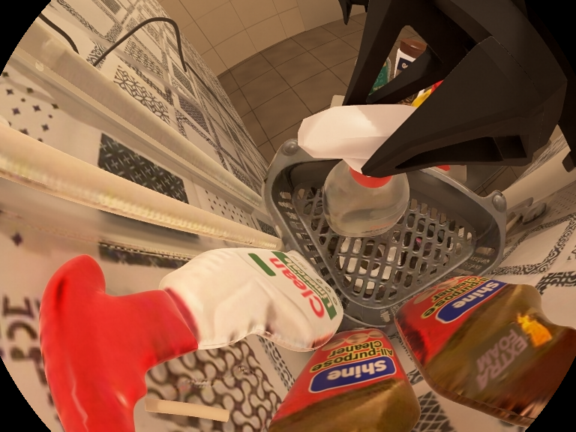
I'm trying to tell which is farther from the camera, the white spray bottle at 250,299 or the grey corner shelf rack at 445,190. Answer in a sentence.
Between the white spray bottle at 250,299 and the grey corner shelf rack at 445,190, the more distant from the lens is the grey corner shelf rack.

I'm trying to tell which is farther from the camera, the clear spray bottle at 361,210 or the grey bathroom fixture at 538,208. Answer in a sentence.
Between the clear spray bottle at 361,210 and the grey bathroom fixture at 538,208, the more distant from the lens is the grey bathroom fixture.

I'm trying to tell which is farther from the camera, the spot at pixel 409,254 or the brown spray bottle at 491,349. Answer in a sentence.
Between the spot at pixel 409,254 and the brown spray bottle at 491,349, the more distant from the lens is the spot at pixel 409,254.

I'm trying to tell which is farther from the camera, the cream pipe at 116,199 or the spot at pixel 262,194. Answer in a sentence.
Between the cream pipe at 116,199 and the spot at pixel 262,194, the more distant from the lens is the spot at pixel 262,194.

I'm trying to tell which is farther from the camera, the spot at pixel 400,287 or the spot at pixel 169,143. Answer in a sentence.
Between the spot at pixel 400,287 and the spot at pixel 169,143, the more distant from the lens is the spot at pixel 400,287.

